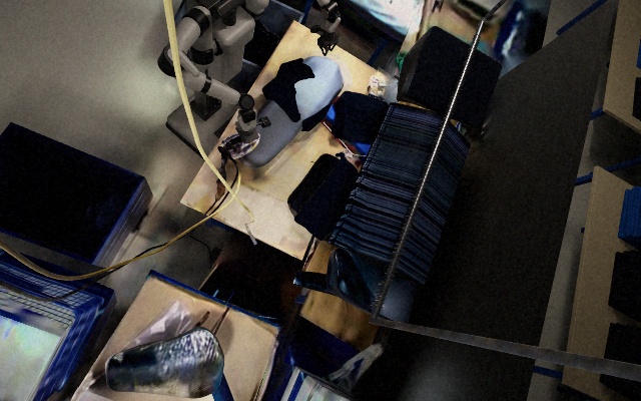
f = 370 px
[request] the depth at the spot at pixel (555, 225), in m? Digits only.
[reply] 1.23
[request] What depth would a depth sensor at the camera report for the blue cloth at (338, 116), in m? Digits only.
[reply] 2.03
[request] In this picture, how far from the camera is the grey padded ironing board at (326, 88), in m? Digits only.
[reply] 2.00
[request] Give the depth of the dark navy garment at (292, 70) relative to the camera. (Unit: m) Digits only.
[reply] 1.97
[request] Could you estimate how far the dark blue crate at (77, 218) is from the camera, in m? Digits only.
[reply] 2.24
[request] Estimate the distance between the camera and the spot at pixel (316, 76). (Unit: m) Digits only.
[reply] 2.00
